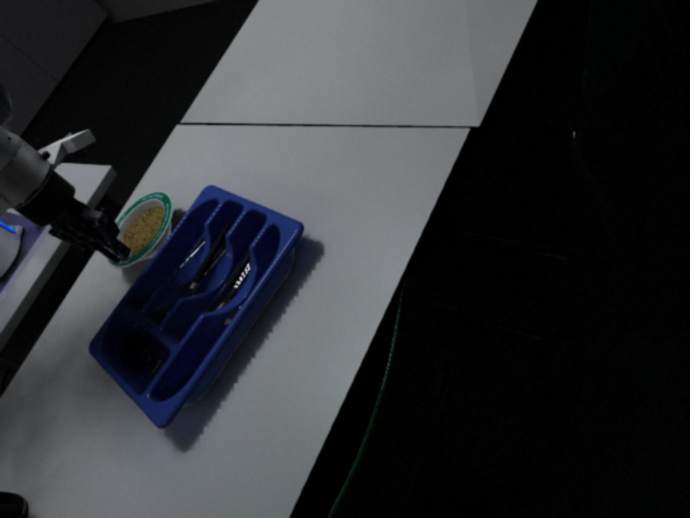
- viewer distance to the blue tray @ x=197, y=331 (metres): 0.89
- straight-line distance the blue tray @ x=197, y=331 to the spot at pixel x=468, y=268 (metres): 0.94
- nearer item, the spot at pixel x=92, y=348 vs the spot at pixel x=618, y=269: spot at pixel x=92, y=348
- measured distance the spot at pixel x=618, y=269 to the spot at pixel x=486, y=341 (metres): 0.35
